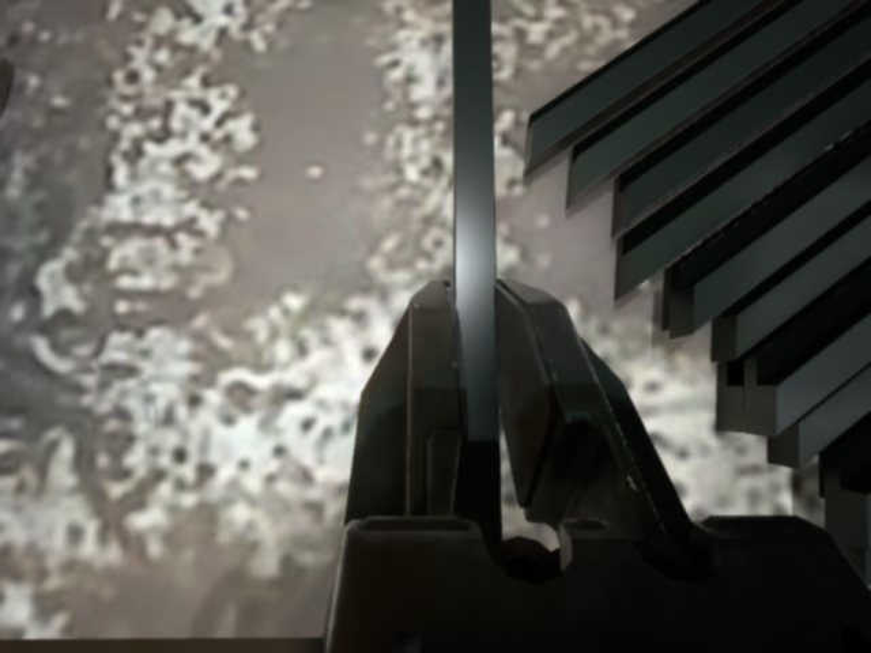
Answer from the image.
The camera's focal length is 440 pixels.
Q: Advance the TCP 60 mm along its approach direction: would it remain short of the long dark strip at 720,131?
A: no
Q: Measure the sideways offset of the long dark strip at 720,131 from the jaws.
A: right 64 mm
